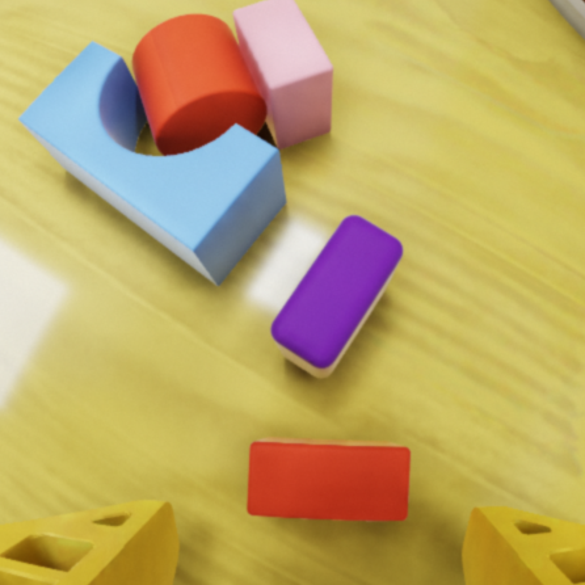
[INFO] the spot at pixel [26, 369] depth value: 5.0 inches
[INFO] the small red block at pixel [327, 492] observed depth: 3.5 inches
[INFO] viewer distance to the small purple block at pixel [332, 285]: 3.8 inches
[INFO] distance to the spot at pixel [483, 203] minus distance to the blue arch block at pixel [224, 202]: 1.1 inches
